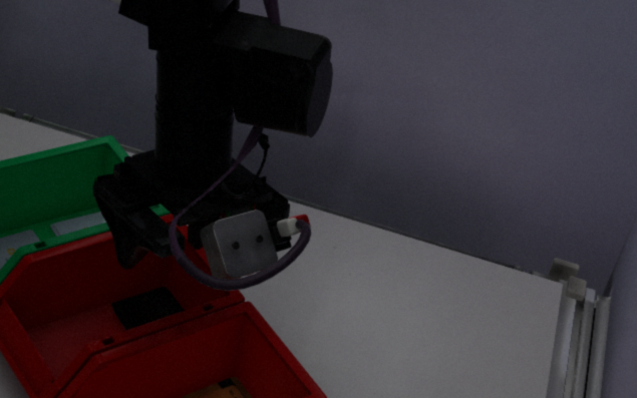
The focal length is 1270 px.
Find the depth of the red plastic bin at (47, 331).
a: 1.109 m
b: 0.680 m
a

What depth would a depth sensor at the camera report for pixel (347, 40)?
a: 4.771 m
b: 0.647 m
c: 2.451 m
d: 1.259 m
d

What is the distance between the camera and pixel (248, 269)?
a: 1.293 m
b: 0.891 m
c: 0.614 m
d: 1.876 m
b

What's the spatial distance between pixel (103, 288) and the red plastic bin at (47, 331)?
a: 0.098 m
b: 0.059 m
b

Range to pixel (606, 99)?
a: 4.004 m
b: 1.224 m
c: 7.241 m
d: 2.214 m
b

